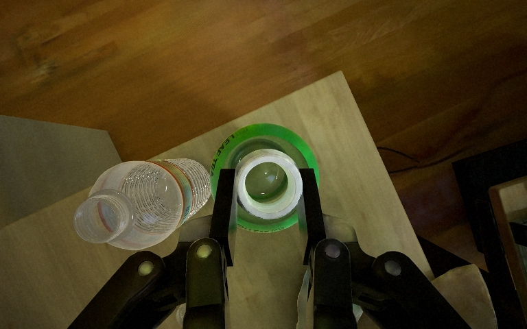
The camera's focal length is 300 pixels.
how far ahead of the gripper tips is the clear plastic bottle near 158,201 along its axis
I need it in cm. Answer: About 2.9cm
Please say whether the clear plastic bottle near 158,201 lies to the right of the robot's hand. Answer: Nope
